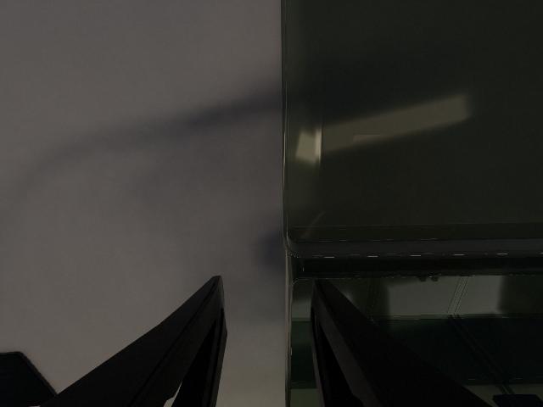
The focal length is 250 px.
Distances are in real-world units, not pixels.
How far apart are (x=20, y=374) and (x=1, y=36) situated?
20.1cm

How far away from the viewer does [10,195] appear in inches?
4.48

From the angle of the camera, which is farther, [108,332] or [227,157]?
[108,332]

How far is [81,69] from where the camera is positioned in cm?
9.3

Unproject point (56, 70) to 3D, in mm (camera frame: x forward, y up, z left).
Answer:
(93, 51, 82)

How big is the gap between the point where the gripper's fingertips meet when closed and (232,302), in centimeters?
5.4

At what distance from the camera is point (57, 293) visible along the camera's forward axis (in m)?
0.14

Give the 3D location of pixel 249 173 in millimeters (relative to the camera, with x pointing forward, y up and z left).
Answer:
(110, 14, 10)

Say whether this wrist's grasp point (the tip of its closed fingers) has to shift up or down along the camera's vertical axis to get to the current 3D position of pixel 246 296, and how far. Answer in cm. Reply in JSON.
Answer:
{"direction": "down", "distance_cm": 1.9}

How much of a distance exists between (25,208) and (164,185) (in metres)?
0.07

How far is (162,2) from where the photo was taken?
3.36 inches

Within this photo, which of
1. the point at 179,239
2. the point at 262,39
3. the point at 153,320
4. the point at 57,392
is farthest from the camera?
the point at 57,392

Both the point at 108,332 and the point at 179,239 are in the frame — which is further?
the point at 108,332

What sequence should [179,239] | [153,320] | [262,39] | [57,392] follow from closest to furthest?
[262,39] → [179,239] → [153,320] → [57,392]

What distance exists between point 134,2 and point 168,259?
0.11 metres

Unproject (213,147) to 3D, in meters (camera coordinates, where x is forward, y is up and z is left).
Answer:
(0.105, 0.024, 0.025)

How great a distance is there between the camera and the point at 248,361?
163 millimetres

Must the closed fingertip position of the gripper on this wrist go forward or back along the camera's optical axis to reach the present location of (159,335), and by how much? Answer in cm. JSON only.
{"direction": "back", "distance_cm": 4.0}

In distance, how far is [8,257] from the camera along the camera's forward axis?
0.419ft

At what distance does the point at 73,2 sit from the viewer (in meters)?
0.09

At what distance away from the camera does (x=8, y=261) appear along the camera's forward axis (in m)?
0.13

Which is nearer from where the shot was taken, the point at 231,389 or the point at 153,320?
the point at 153,320

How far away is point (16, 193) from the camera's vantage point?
11.3cm

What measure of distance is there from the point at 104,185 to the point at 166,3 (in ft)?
0.26

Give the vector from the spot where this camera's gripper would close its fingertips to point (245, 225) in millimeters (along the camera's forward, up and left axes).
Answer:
(25, 23, 11)

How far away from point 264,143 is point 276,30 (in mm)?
41
